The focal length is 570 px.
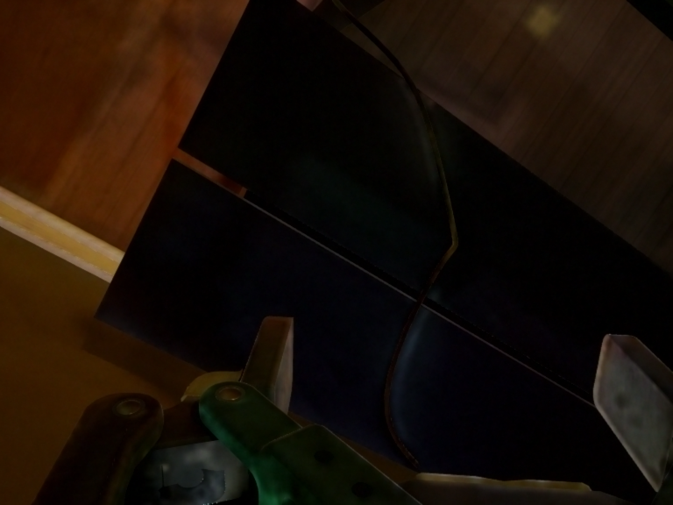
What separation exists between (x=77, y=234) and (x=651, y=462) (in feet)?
3.392

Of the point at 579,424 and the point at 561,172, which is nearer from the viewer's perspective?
the point at 579,424

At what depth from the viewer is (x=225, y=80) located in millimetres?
582

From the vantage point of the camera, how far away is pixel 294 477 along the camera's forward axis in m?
0.086

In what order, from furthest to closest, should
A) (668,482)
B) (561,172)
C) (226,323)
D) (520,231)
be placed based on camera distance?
(561,172)
(520,231)
(226,323)
(668,482)

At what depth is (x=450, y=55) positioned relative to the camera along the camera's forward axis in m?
1.088

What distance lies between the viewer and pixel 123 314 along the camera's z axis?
0.617 m

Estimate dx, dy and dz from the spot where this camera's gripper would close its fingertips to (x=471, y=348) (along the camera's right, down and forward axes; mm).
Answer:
(140, 96, 543)

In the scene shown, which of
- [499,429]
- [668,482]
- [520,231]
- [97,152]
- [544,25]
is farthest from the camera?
[544,25]

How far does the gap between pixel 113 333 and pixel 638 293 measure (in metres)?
0.715

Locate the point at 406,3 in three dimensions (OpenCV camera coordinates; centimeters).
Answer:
(12.9, -45.9, 104.9)

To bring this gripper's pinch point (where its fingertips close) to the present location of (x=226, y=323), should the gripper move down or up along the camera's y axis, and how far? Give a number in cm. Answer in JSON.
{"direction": "down", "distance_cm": 5.5}

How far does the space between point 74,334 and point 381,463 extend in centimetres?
52.3

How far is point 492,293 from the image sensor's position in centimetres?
70.1

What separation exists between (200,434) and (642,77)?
4.325 ft

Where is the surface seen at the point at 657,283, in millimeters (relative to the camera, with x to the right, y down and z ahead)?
(422, 41, 747)

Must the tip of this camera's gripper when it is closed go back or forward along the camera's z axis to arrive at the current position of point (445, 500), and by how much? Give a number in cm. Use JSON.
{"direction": "back", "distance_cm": 8.0}

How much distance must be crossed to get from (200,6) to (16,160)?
414 mm

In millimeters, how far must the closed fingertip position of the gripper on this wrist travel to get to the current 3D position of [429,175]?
499

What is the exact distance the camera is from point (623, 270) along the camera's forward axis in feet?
2.401

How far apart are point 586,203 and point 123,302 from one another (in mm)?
990

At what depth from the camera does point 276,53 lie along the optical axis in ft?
1.923

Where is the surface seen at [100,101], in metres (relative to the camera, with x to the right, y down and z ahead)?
(-0.409, -0.262, 0.984)

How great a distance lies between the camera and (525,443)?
76.4 centimetres

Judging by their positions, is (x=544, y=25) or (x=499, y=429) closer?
(x=499, y=429)

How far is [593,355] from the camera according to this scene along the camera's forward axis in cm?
75.3
